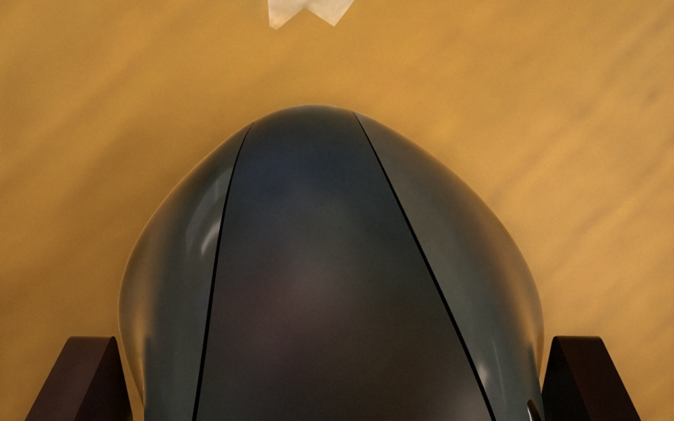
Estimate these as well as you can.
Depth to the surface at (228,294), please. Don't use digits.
ninety-seven millimetres
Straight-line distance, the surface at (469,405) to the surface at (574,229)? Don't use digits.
ninety-two millimetres
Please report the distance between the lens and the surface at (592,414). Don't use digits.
ninety-seven millimetres
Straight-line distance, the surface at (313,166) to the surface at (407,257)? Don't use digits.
nineteen millimetres
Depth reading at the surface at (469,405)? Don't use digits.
ninety-one millimetres
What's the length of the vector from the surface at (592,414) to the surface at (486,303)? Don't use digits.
twenty-one millimetres
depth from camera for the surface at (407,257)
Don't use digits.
ninety-six millimetres
